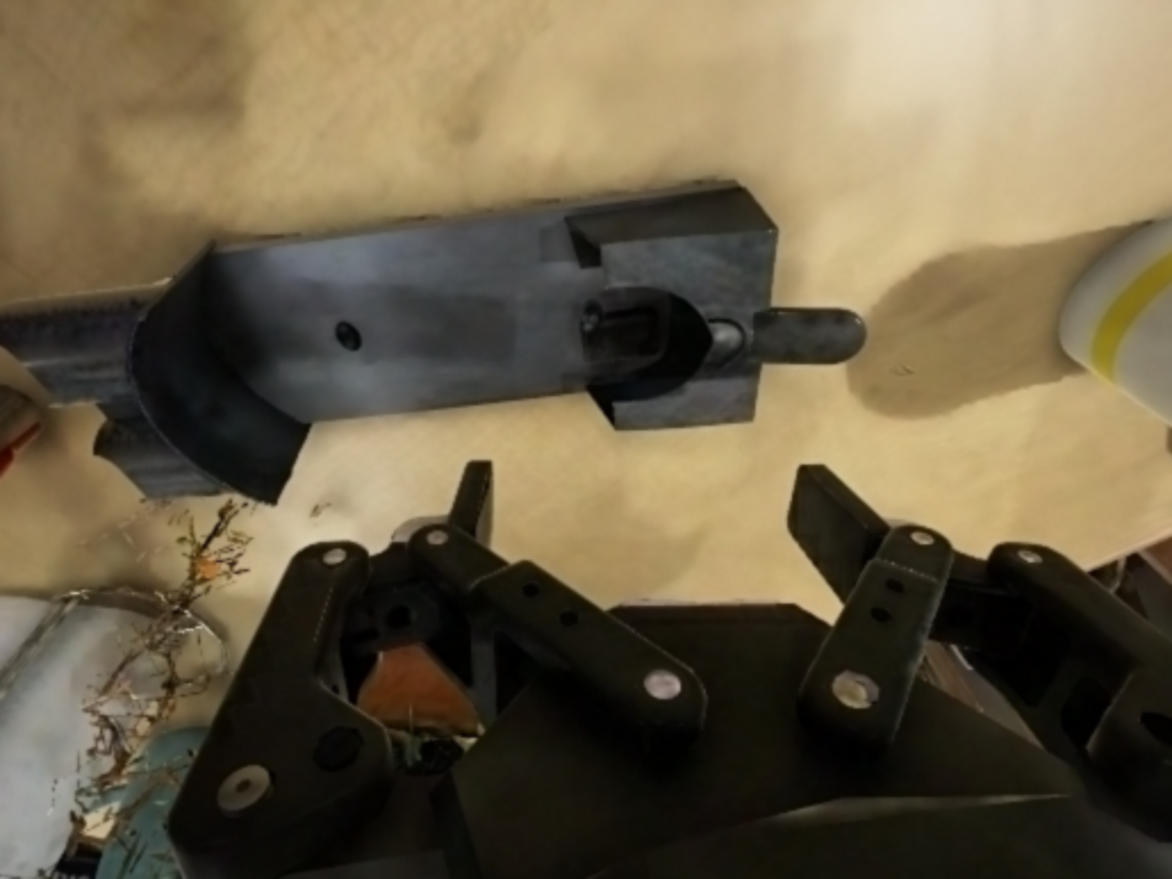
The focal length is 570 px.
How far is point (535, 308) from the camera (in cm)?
27.0
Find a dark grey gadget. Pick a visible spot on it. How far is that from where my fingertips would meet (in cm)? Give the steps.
Where the fingertips would meet: pixel (638, 468), depth ≈ 17.4 cm
Dark grey gadget: pixel (290, 324), depth ≈ 27.1 cm
Forward = object depth - fingertip depth = 27.1 - 17.4 = 9.7 cm
Right of the fingertips ≈ -15.4 cm
Down from the fingertips ≈ -6.6 cm
Distance = sqrt(forward^2 + right^2 + down^2) = sqrt(9.7^2 + (-15.4)^2 + (-6.6)^2) = 19.4 cm
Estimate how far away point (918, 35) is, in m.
0.220
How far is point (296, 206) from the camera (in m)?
0.250
